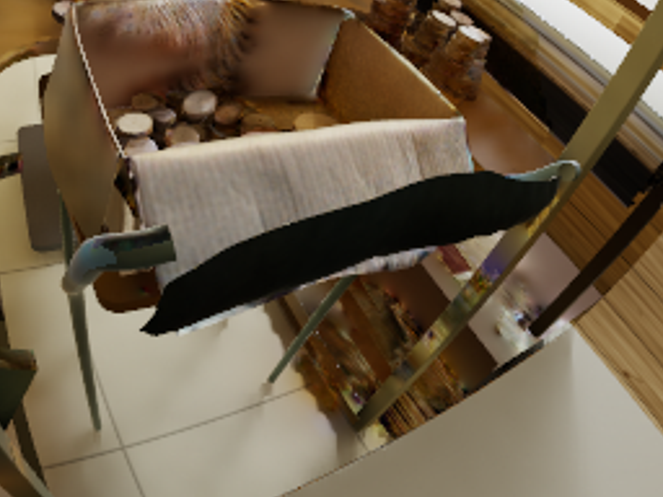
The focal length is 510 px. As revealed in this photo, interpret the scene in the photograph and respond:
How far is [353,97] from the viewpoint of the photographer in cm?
66.0

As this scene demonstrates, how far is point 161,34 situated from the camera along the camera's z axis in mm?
527

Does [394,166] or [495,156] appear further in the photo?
[495,156]

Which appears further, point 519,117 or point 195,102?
point 519,117

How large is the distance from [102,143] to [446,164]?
0.328 m

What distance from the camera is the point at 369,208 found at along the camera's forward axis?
0.294 meters

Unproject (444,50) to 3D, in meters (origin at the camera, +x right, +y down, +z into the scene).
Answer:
(0.159, -0.277, 0.669)

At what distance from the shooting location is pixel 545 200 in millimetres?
412

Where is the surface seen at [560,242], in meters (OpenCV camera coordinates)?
(0.758, -0.003, 1.585)

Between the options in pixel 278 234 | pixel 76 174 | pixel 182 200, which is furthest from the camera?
pixel 76 174

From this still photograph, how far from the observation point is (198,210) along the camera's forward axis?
1.155 feet

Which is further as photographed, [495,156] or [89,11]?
[495,156]

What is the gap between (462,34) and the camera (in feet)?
2.090

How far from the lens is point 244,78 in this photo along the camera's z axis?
64.3cm

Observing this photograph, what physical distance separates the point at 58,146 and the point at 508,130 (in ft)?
1.967

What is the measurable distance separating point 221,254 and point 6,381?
29.3 centimetres

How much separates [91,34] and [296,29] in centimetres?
26.8

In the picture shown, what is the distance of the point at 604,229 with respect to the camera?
143.6cm

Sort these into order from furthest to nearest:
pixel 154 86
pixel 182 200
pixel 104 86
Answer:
pixel 154 86 > pixel 104 86 > pixel 182 200

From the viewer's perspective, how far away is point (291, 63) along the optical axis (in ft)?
2.171

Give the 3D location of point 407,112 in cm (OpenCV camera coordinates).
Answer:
(9.1, -16.2, 59.0)

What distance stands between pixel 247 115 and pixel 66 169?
25.3cm

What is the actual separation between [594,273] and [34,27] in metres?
1.198
